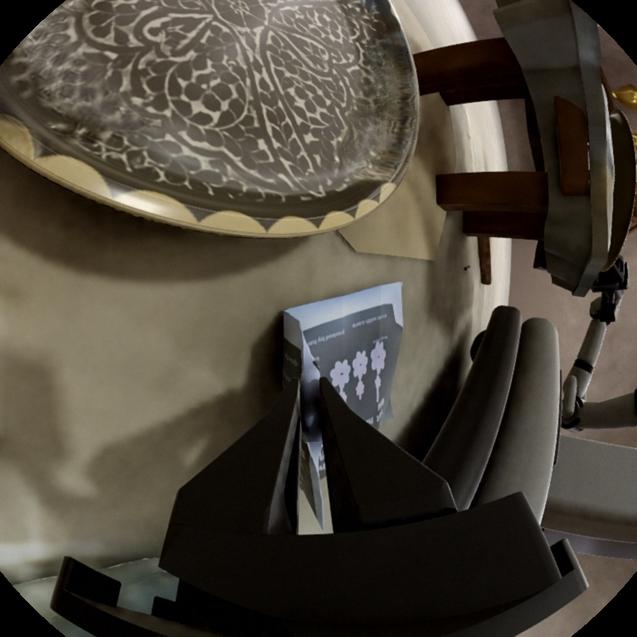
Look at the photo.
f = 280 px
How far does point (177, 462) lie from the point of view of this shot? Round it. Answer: 12 cm
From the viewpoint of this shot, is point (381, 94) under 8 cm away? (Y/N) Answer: N
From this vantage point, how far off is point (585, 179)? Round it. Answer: 17 cm
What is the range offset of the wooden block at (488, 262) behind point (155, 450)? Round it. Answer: 46 cm
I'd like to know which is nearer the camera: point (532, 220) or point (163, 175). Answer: point (163, 175)
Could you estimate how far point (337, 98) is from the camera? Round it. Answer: 14 cm
